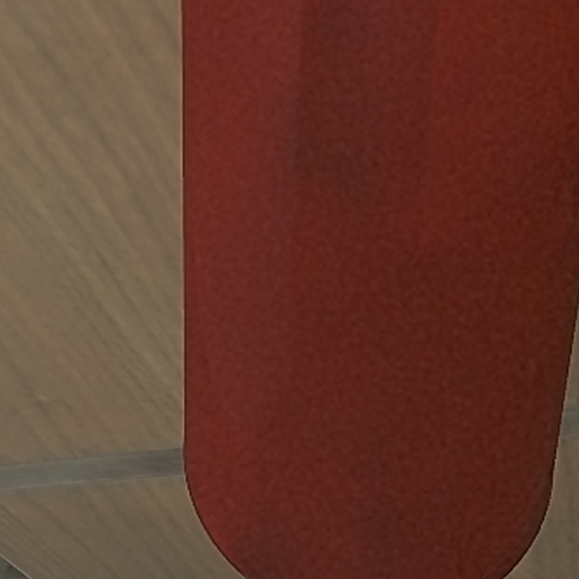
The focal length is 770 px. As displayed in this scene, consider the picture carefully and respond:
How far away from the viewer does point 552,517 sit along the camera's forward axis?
31.0cm

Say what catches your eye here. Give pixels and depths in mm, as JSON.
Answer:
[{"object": "red cup", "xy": [456, 86], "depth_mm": 81}]

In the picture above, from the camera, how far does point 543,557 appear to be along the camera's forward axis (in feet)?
1.11

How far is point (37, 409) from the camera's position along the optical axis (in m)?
0.27

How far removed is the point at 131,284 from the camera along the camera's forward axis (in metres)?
0.21

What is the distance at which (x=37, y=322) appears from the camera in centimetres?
22.9

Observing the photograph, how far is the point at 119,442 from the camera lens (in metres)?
0.28
